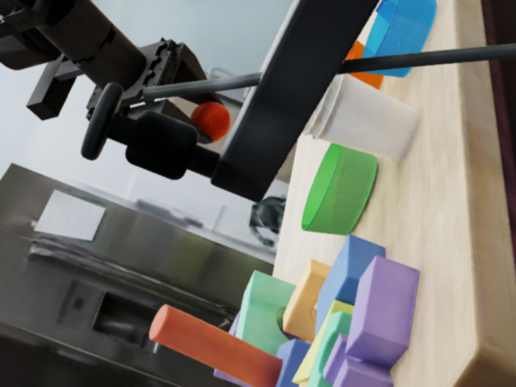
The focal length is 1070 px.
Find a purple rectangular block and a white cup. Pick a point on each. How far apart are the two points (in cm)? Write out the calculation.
Purple rectangular block: at (386, 293), depth: about 84.1 cm
White cup: at (371, 133), depth: about 106.9 cm
Gap in the image plane: about 13.8 cm
Depth gap = 106.9 - 84.1 = 22.8 cm
Straight-line distance = sqrt(gap in the image plane^2 + depth gap^2) = sqrt(13.8^2 + 22.8^2) = 26.7 cm
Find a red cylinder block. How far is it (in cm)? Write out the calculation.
Position in the image: (180, 330)
Edges: (208, 365), (224, 331)
Size in the image = sqrt((224 - 208)^2 + (365 - 331)^2) = 38 px
True size: about 3.6 cm
Depth = focal length * true size / size in the image = 1070 * 3.6 / 38 = 101.4 cm
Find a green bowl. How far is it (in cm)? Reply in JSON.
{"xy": [347, 180], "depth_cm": 115.8}
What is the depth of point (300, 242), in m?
1.514
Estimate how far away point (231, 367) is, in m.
1.054
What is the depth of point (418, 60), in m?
0.389
